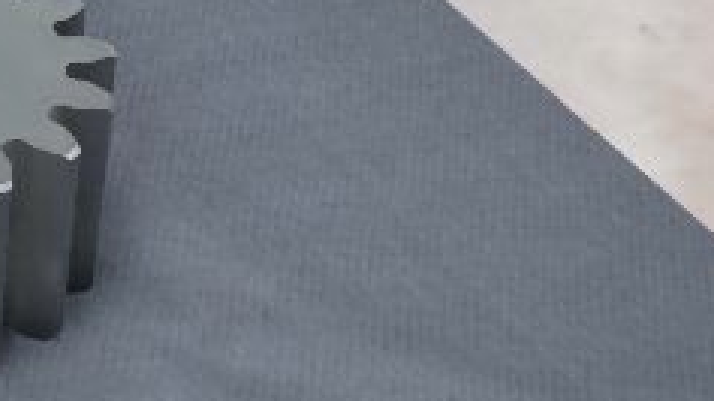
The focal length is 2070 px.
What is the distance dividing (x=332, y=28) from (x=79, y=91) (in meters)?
0.06

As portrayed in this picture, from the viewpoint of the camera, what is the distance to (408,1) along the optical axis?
0.27 metres

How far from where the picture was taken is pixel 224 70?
0.826 ft

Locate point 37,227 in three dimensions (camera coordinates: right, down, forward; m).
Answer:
(-0.031, 0.003, 0.202)

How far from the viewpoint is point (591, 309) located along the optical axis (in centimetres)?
23.0

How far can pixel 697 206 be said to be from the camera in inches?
66.84

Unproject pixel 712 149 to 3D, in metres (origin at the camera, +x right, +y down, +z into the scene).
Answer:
(0.299, -0.043, 1.759)

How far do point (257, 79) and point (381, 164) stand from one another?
2.0cm

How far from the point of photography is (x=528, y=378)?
0.22m

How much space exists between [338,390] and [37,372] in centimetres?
3.1

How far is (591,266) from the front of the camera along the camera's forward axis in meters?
0.24

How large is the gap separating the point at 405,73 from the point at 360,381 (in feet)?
0.18

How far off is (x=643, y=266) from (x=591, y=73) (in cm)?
158.9

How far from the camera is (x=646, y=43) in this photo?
6.106 ft

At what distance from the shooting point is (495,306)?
228 mm

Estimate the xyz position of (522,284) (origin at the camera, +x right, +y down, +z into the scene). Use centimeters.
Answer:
(1.8, 0.9, 23.1)

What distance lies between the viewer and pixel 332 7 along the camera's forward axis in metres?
0.27
